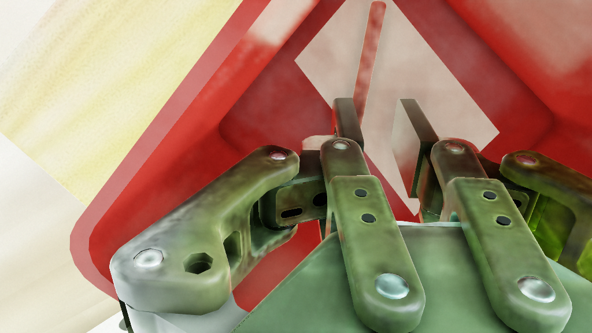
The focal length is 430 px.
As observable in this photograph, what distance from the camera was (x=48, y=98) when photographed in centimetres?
19.0

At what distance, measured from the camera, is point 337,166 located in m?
0.11

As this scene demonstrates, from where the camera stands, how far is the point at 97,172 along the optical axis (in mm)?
204

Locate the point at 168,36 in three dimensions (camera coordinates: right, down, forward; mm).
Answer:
(-53, -54, 177)

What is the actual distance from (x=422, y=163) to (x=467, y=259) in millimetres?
49

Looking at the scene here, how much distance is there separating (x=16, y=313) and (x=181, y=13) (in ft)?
5.64

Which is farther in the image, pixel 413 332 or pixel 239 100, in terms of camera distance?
pixel 239 100

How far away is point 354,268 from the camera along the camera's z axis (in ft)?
0.26

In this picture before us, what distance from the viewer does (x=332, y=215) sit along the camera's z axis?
0.338ft

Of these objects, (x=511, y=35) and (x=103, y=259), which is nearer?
(x=103, y=259)

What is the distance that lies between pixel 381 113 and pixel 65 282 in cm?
154.8

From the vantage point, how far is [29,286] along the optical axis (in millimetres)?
1448

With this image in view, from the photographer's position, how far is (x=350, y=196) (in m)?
0.10

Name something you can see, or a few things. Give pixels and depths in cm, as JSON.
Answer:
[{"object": "thin reddish-pink rod", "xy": [362, 72], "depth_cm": 16.8}]

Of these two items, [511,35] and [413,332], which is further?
[511,35]

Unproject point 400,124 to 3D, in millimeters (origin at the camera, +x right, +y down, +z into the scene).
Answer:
(38, -15, 157)

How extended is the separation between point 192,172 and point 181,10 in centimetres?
6.7

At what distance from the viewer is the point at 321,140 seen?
138 mm
